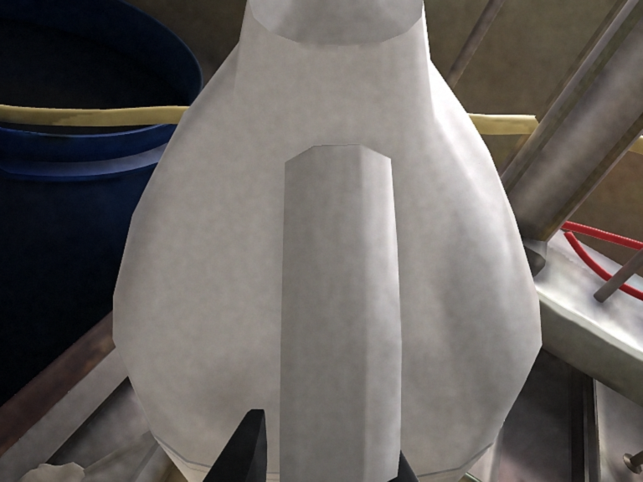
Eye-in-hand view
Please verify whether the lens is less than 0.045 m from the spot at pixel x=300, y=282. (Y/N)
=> N.
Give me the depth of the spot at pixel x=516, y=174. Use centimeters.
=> 49.0 cm.
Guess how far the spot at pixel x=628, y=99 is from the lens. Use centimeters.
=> 42.9 cm.
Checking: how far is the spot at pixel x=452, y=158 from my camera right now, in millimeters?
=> 110 mm.
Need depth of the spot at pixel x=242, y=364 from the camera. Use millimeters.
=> 115 mm.
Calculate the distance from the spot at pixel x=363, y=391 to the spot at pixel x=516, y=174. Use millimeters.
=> 451 mm.
